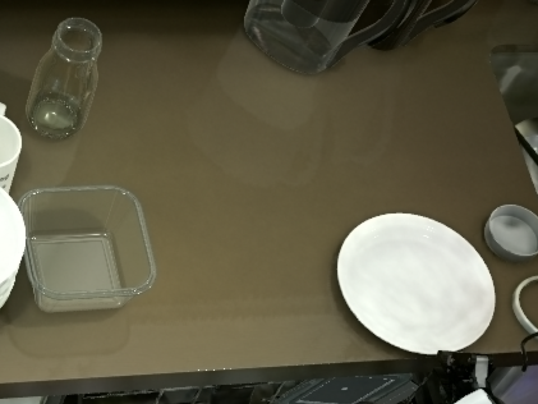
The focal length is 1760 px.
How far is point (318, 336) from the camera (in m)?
2.104
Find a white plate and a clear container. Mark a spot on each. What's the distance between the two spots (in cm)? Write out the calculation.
White plate: at (436, 270), depth ≈ 217.8 cm
Clear container: at (110, 260), depth ≈ 210.0 cm
Gap in the image plane ≈ 40.6 cm
Depth gap = 217.8 − 210.0 = 7.8 cm
Straight-line distance = √(gap in the image plane² + depth gap²) = √(40.6² + 7.8²) = 41.3 cm
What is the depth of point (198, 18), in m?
2.337
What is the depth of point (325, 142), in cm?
226.4
